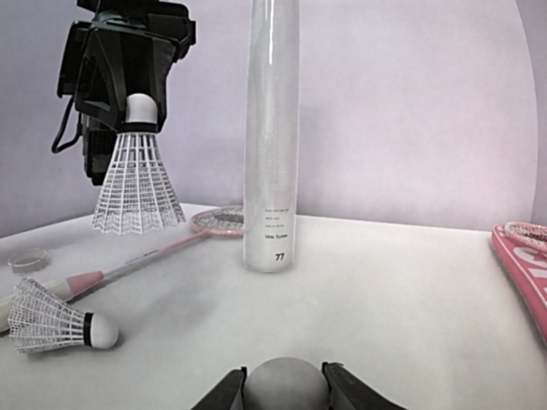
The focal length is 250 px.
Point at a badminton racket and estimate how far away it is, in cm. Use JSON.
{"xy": [63, 285], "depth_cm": 17.7}
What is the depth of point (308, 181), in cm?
61.7
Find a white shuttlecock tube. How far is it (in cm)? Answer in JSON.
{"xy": [278, 123], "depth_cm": 26.8}
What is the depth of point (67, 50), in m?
0.124
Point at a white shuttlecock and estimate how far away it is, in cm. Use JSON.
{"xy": [140, 111], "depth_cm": 12.4}
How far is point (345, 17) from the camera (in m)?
0.512
